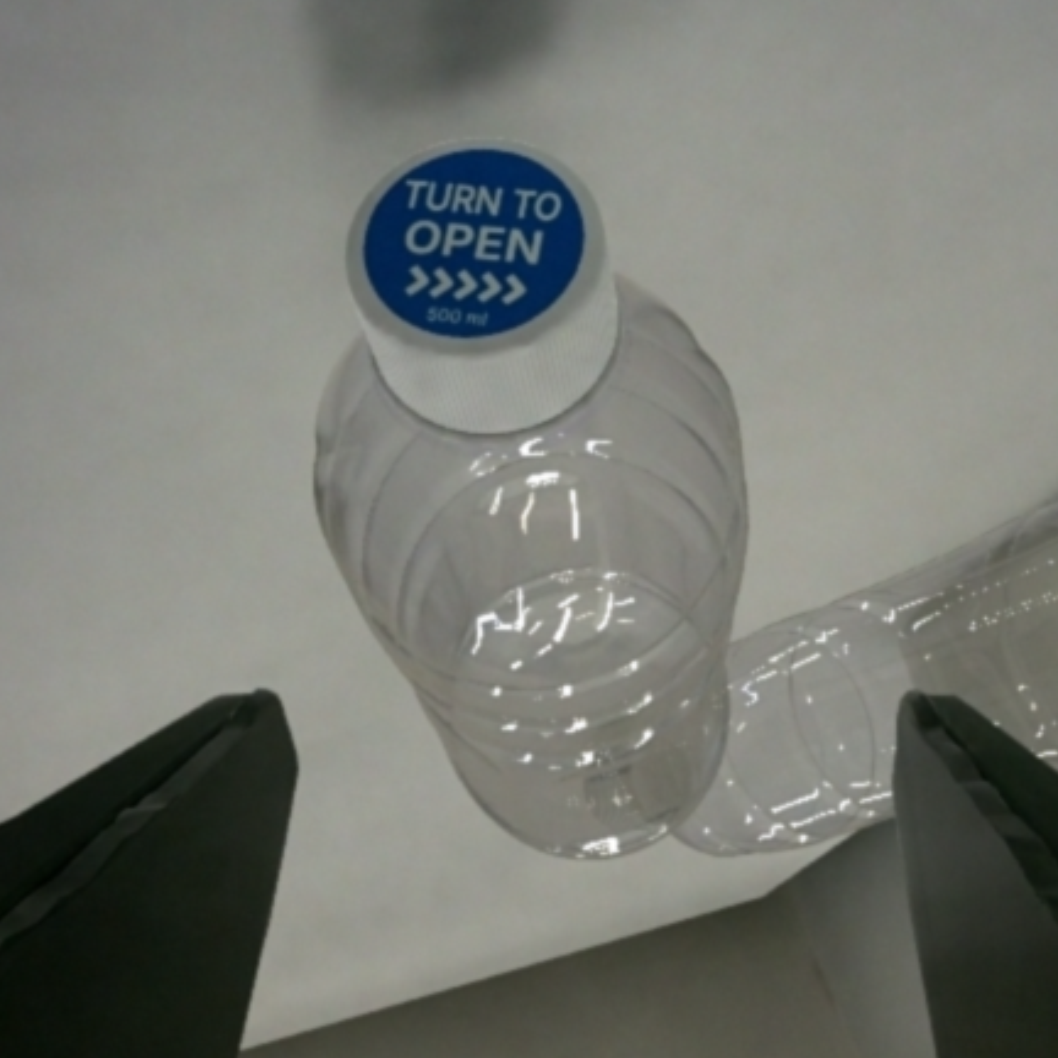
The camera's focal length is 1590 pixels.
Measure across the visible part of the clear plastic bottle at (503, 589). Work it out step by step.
True size ≈ 5.7 cm
Opposite edges: (365, 621), (746, 535)
Size in pixels = √((746 - 365)² + (621 - 535)²) = 391 px
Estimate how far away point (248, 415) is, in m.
0.257
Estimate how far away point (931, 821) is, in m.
0.130
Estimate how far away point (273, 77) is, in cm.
18.8
